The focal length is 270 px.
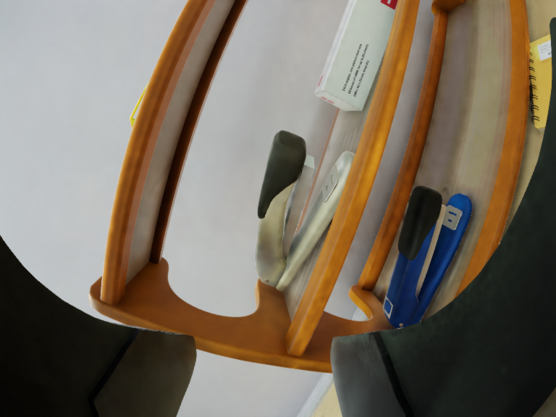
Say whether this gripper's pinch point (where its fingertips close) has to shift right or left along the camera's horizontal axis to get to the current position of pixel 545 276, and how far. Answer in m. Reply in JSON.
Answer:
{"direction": "right", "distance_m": 0.031}

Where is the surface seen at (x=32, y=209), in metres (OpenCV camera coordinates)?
(-0.394, 0.002, 0.306)

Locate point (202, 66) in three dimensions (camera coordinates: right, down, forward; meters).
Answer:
(-0.063, -0.118, 0.196)

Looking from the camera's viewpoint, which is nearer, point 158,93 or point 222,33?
point 158,93

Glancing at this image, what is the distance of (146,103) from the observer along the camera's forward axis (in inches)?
5.09

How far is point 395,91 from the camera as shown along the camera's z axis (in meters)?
0.14

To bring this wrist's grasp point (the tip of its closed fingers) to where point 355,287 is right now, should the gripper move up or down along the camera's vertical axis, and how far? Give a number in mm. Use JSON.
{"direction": "down", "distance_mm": 60}

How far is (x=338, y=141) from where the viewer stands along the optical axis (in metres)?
0.24

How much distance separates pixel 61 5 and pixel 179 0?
9.10 inches

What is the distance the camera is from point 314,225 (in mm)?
201

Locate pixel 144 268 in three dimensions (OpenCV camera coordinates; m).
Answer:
(-0.115, 0.052, 0.209)

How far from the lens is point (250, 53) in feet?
1.04

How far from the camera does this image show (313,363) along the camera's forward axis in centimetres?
16.4

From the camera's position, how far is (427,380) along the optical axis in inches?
1.30

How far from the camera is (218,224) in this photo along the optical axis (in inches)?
13.60

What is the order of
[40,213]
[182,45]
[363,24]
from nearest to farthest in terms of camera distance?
[182,45] → [363,24] → [40,213]

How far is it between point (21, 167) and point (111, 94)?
8.19 inches

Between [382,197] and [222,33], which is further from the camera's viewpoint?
[382,197]

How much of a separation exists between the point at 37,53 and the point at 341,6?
0.50 metres

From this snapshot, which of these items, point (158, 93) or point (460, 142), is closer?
point (158, 93)

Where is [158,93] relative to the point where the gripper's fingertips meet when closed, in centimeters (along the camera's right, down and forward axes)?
(-5.9, -11.2, 3.4)

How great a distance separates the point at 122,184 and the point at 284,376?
1.349 ft

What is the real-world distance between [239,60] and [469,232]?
336 mm

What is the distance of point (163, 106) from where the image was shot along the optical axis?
0.459ft

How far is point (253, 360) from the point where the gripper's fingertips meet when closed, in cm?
8.3

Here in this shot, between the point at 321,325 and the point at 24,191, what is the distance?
1.552 feet

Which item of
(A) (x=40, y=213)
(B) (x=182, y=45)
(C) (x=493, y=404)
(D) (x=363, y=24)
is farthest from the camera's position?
(A) (x=40, y=213)
